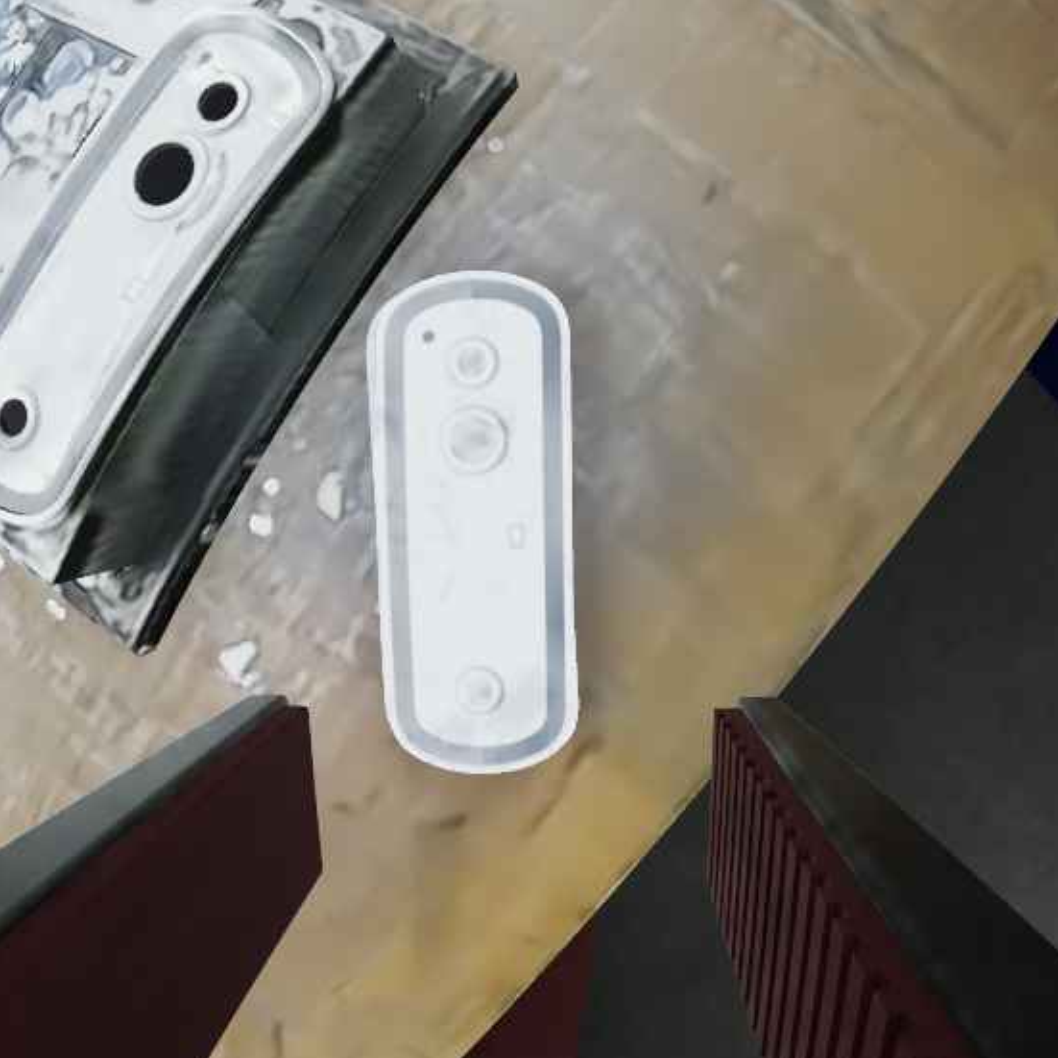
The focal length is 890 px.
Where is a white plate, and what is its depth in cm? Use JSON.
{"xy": [482, 561], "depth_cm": 17.0}
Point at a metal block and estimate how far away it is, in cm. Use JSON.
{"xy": [137, 265], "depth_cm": 12.5}
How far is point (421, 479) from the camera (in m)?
0.167
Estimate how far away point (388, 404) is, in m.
0.164
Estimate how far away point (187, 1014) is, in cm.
6.1
